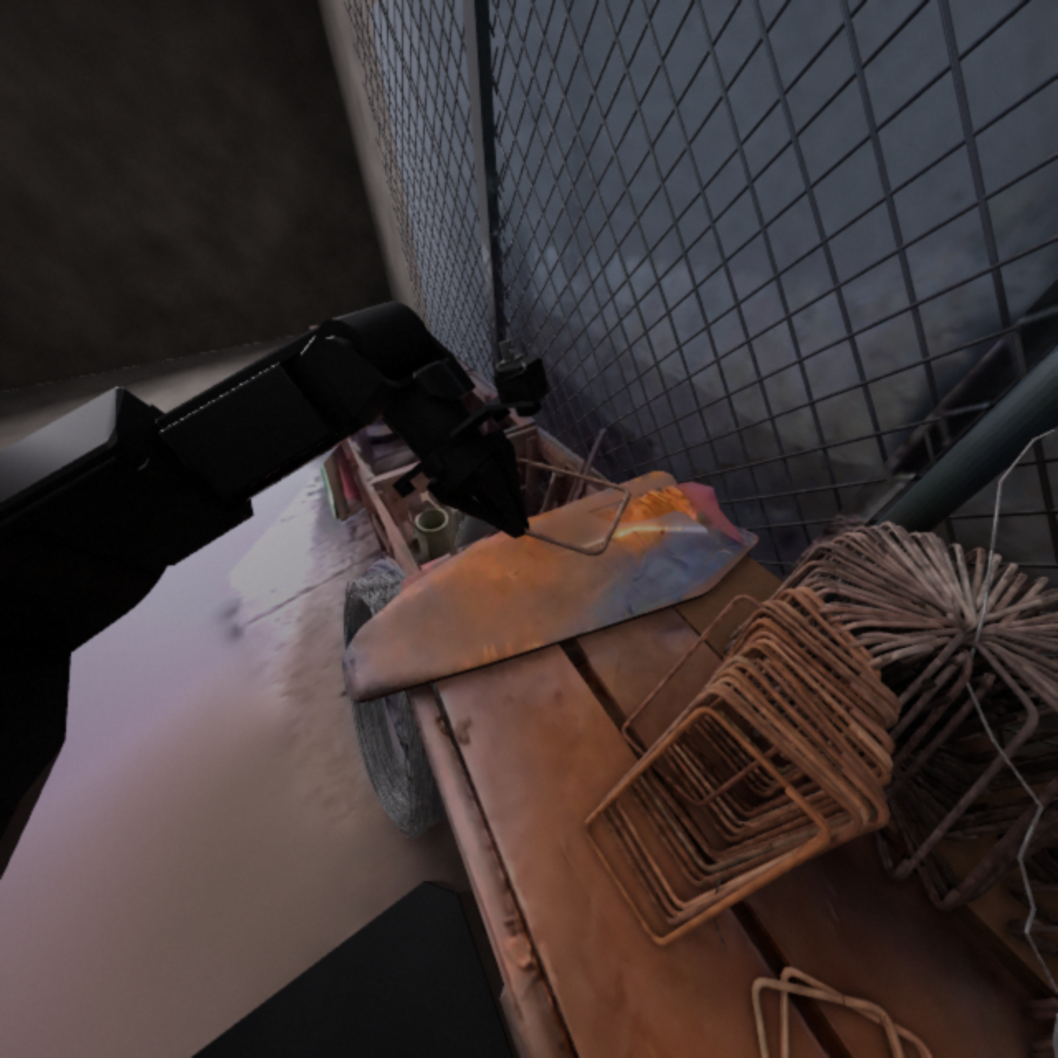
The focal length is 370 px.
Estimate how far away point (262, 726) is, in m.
1.36
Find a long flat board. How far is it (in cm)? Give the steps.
Location: (668, 557)
Edges: (350, 643), (705, 530)
Apparent size = √((705 − 350)² + (643 − 530)²) = 373 px
Actual size ≈ 56.1 cm
Depth = focal length × actual size ÷ apparent size = 370 × 56.1 ÷ 373 = 55.6 cm
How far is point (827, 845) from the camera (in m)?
0.24
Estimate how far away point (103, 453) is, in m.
0.23
